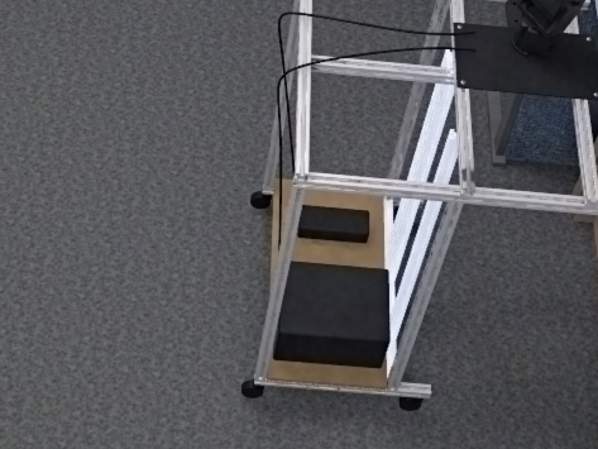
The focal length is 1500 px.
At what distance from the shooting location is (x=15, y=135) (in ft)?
10.309

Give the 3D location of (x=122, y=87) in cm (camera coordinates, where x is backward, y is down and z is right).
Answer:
(-325.1, -29.6, -38.5)

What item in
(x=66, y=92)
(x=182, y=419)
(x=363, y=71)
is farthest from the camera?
(x=66, y=92)

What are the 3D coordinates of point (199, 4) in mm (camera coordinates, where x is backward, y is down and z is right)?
(-3420, -503, -228)

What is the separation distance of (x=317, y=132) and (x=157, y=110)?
0.350 metres

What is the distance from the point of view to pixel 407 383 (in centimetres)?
282.8

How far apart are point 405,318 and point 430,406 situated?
19.8cm

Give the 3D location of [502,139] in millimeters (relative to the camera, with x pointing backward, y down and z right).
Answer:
(-3207, -180, 433)

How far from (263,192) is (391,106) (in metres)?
0.421

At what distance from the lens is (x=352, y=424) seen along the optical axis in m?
2.851

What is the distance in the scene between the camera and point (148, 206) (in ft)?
10.104

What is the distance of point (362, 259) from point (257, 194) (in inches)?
10.82

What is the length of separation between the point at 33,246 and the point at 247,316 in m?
0.450

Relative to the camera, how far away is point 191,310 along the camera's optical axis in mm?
2950

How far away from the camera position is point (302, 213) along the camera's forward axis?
2.964m

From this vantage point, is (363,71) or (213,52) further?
(213,52)

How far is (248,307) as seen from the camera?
297.0 cm

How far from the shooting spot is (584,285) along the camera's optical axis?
10.170 feet

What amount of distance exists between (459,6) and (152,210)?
2.826ft

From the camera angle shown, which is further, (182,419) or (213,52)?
(213,52)

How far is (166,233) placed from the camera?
304.7 cm

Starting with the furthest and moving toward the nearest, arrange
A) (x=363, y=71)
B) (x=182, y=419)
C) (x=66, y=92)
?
1. (x=66, y=92)
2. (x=182, y=419)
3. (x=363, y=71)
